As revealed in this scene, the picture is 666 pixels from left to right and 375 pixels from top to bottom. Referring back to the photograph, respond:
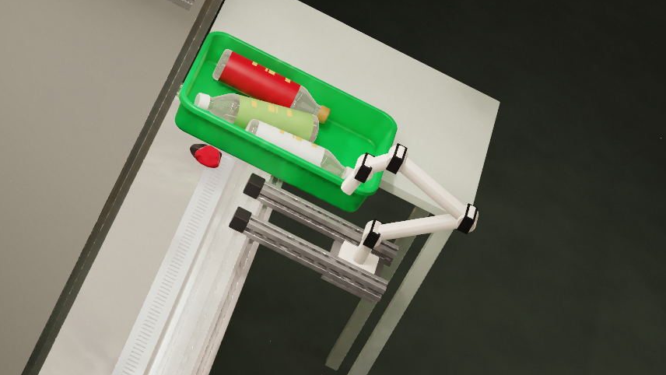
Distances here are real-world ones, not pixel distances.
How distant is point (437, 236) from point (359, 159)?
0.465m

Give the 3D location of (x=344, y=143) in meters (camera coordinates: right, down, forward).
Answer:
(0.021, -0.083, 4.680)

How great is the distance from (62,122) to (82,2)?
17.9 cm

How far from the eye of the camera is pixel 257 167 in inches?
176.77

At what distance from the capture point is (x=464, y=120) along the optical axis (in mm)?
4940

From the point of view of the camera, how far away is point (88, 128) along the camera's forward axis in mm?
3187

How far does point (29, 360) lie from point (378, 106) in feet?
5.123

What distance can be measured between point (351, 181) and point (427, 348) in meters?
1.407

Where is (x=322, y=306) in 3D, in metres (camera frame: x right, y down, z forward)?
(-0.024, 0.268, 5.590)

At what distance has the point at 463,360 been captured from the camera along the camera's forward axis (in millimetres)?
5661

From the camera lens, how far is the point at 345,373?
5436mm

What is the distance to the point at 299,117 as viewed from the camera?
14.995 feet

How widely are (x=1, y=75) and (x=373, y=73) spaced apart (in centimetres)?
183.3

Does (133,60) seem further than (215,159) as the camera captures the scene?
No

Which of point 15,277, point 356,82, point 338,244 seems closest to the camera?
point 15,277

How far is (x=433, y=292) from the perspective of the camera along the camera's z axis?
5.821 metres

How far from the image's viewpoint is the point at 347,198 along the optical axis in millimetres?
4485

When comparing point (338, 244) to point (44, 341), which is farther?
point (338, 244)

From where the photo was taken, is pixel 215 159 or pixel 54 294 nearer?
pixel 54 294

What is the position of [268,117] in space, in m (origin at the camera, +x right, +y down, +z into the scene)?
(-0.119, -0.129, 4.541)

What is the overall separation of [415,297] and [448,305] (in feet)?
0.291

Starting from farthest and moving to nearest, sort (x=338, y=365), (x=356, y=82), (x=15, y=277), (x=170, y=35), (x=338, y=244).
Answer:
(x=338, y=365) → (x=356, y=82) → (x=338, y=244) → (x=15, y=277) → (x=170, y=35)

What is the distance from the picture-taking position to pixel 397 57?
16.460ft
